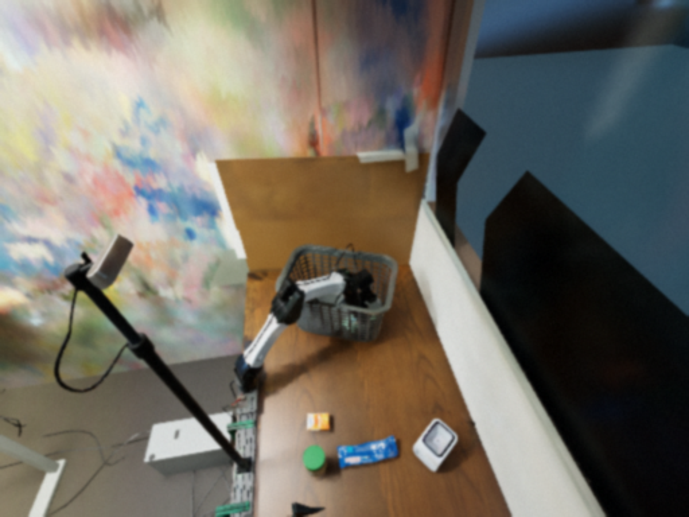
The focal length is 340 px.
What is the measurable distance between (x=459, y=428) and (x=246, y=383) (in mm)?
739

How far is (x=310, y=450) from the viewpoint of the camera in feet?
3.37

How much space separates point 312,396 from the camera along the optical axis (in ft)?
4.05

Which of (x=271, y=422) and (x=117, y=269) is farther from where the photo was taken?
(x=271, y=422)

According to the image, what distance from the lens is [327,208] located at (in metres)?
1.45

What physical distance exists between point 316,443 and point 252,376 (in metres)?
0.31

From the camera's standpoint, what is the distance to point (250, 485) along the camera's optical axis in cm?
102.4

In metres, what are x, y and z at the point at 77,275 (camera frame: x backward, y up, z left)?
(-0.457, -0.023, 0.363)

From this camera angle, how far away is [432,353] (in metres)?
1.35

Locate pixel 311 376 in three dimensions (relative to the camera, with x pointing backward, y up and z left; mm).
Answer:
(-1290, -452, 126)

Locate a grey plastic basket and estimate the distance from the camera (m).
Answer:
(334, 331), 1.349 m

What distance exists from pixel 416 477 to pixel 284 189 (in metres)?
1.12

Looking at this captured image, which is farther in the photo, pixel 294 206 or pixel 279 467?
pixel 294 206

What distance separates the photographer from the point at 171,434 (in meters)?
1.62

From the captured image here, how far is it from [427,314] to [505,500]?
2.256ft

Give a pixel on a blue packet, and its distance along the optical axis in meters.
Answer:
[370,453], 1.077 meters

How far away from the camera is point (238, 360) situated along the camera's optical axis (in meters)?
1.16

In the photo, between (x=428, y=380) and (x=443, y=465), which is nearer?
(x=443, y=465)

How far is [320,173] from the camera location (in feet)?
4.39
